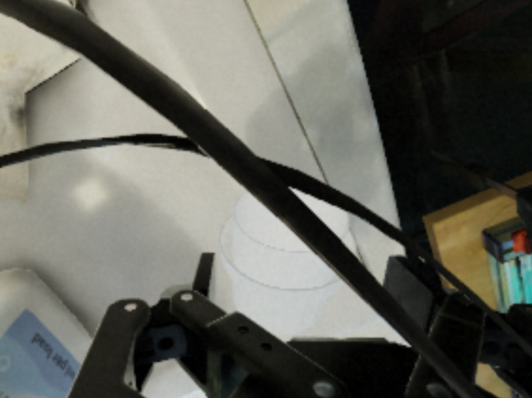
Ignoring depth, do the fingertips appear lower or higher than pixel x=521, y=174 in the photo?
lower
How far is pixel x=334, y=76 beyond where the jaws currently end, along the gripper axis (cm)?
2.7
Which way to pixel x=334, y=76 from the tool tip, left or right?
right
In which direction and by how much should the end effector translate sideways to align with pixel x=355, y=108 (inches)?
right 1.3
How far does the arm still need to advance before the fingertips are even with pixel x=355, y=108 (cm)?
3.0
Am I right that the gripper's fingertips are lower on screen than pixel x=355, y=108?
yes
